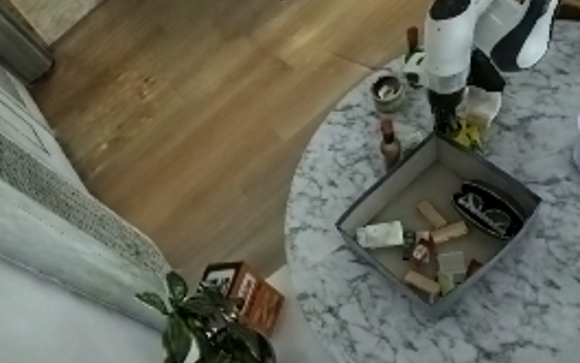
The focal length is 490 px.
what is distance of the surface at 329,208 to the camera
(in m) Just the number. -> 1.22
Has the storage box @ 443,165 got more than 0.6 metres of space between it and the camera? (yes/no) -> yes
Which is nearest the camera out of the surface at 68,228 and the surface at 325,90? -> surface at 68,228
Which one is closer to the lens, the surface at 565,20 or the surface at 184,189, in this image? -> surface at 565,20
What is the depth value of the surface at 230,97, in m? Just the number. -> 2.60
From where this photo was taken, how far away is the surface at 202,158, in m? Just the number. -> 2.44
distance the storage box @ 443,165 and the surface at 230,97
(in m) Just the number. -> 1.62
How far would I have to move to get from the surface at 202,158 to the surface at 184,189 in a straight line, in m? Just the number. -> 0.18
